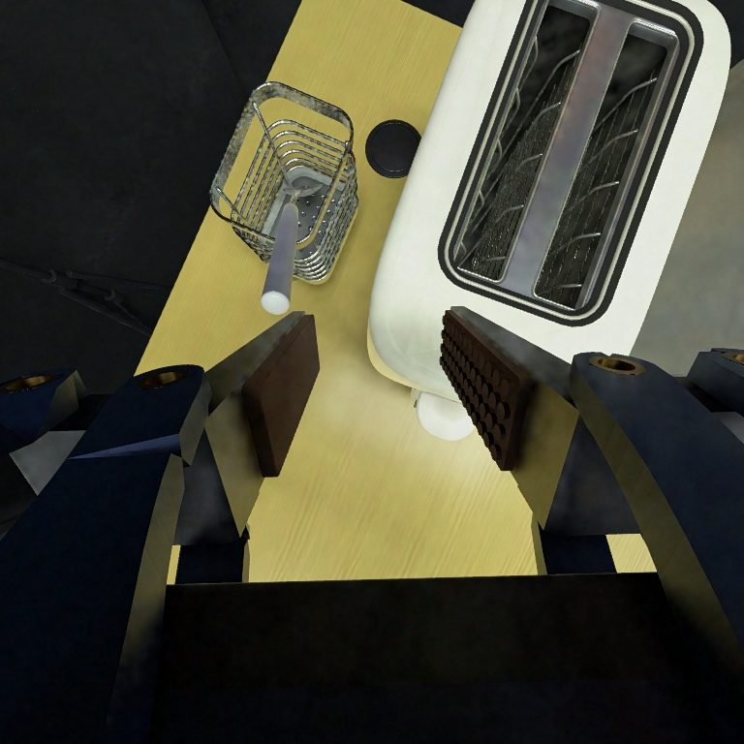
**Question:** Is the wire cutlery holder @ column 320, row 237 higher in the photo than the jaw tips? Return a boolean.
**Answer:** true

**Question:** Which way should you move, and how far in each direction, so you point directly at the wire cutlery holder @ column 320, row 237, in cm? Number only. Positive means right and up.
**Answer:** -5.2, 3.3

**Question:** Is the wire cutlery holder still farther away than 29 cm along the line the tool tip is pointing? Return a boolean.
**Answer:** false

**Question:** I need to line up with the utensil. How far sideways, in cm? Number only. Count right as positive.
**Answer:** -4.9

